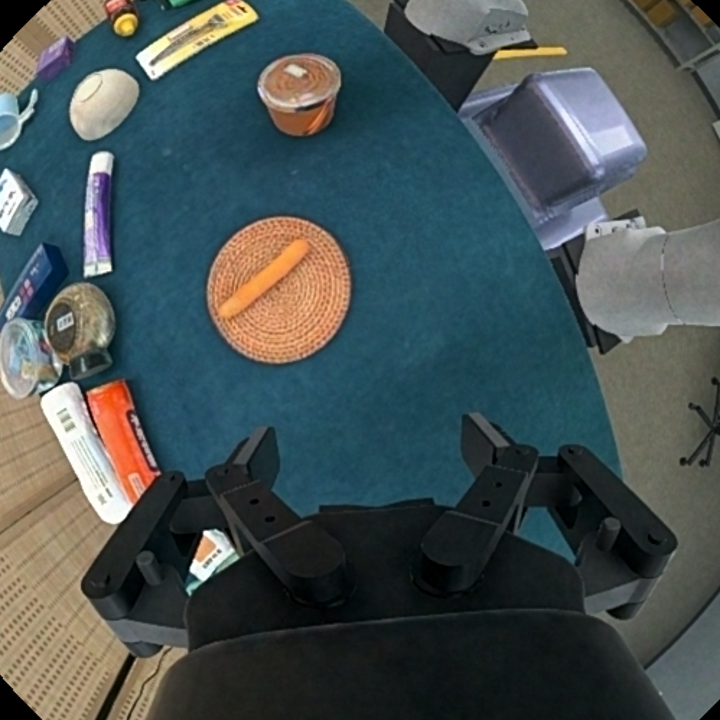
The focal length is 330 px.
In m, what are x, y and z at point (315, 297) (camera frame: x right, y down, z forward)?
(-0.048, -0.067, 0.353)

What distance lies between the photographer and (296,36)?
315 millimetres

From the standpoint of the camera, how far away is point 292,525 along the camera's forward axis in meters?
0.066

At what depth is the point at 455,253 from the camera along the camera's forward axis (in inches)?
14.42

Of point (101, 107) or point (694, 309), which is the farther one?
point (101, 107)

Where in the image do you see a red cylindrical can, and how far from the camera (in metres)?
(132, 456), 0.313 metres

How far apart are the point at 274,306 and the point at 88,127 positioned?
407mm

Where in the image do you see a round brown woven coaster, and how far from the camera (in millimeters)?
[274,319], 352 millimeters

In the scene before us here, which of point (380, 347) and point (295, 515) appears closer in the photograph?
point (295, 515)

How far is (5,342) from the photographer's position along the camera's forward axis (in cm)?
27.1

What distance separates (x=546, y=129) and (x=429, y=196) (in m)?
0.264

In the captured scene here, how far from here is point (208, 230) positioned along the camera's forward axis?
341mm

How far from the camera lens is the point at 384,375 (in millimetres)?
374

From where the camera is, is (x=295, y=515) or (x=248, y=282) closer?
(x=295, y=515)

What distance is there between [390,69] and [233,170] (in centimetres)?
25.5

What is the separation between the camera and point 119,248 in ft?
1.088

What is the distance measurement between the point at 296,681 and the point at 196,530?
9.5 cm

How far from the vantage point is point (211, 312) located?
34.5cm

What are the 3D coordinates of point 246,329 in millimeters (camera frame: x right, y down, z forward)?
(-125, -33, 350)
